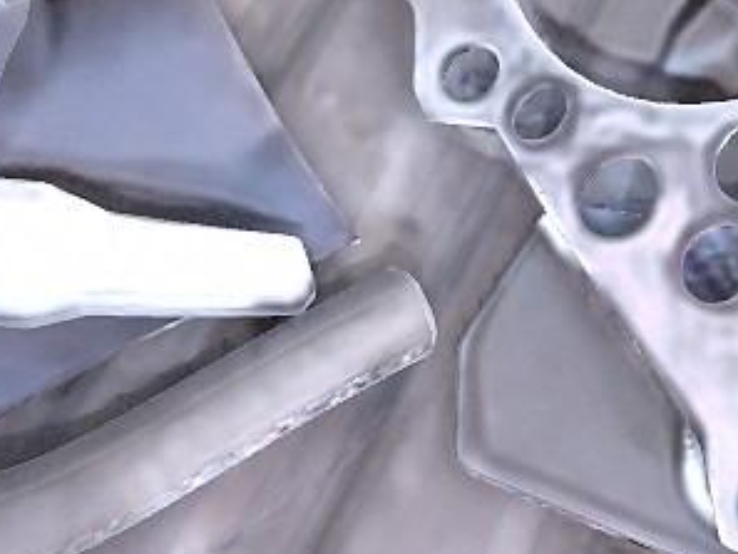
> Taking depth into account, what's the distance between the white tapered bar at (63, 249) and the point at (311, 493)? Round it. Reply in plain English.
Between the white tapered bar at (63, 249) and the point at (311, 493), the distance is 10 centimeters.
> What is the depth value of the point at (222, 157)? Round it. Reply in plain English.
Measured from the camera, the point at (222, 157) is 48 centimeters away.
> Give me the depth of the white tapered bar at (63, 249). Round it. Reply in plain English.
The white tapered bar at (63, 249) appears at a camera distance of 44 centimeters.
